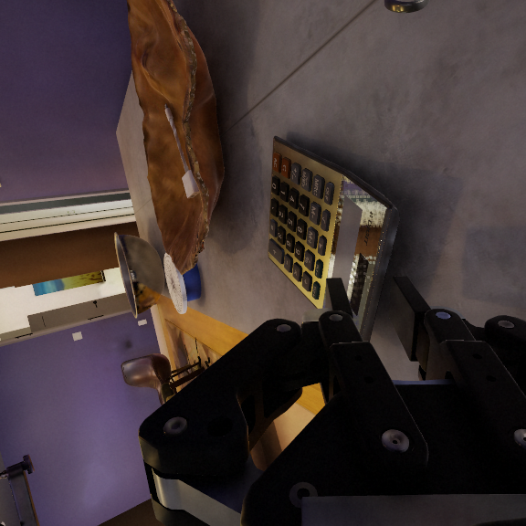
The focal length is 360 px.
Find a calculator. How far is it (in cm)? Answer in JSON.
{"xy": [314, 214], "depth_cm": 23.1}
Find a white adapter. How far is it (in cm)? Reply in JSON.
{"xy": [188, 181], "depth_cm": 42.9}
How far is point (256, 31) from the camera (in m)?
0.273
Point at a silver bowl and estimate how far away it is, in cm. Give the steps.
Position in the image: (149, 283)
Endpoints: (133, 235), (150, 306)
Apparent size = √((150 − 133)² + (306 − 235)²) = 73 px
Physical size ≈ 16.0 cm
Depth = focal length × physical size ÷ apparent size = 360 × 16.0 ÷ 73 = 78.9 cm
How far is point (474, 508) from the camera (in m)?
0.061
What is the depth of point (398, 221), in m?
0.164
